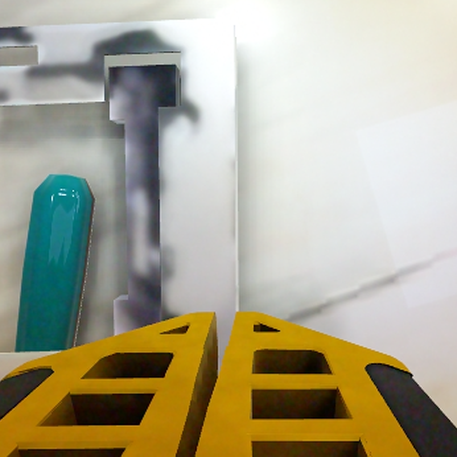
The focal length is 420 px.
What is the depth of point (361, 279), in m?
0.170
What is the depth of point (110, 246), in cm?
16.9
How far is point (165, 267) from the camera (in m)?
0.147
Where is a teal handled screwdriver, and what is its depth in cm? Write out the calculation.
Pixel: (58, 297)
Endpoints: (44, 351), (66, 174)
Apparent size = sqrt((66 - 44)^2 + (351 - 174)^2) = 178 px
Real size ≈ 6.3 cm
Distance = focal length * real size / apparent size = 420 * 6.3 / 178 = 14.9 cm
